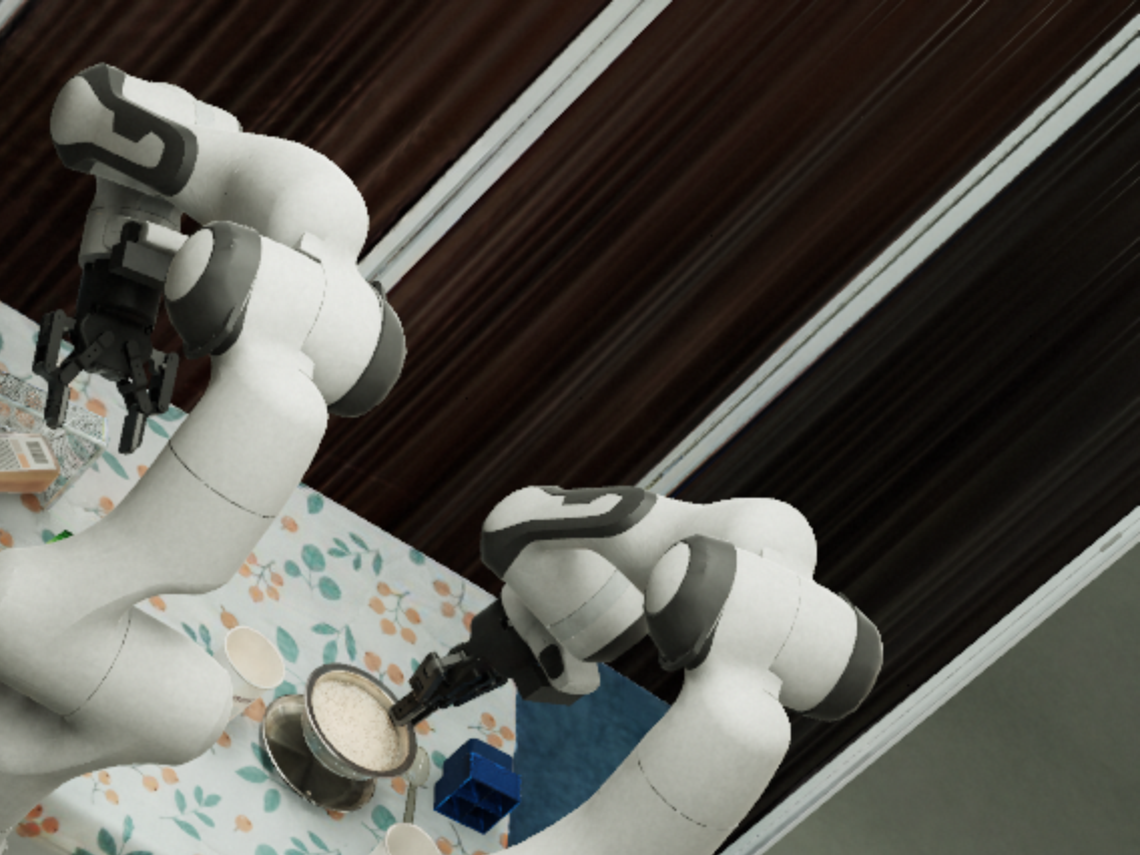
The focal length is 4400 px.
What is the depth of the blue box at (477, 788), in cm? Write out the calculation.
True span ≈ 8.6 cm
Edges: (460, 824), (498, 748)
Span in the image = sqrt((498 - 460)^2 + (824 - 748)^2) = 85 px
Distance = focal length * true span / span in the image = 4400 * 8.6 / 85 = 445.2 cm
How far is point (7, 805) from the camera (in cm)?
375.6
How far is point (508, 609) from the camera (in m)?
4.25
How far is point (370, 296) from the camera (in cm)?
371.5
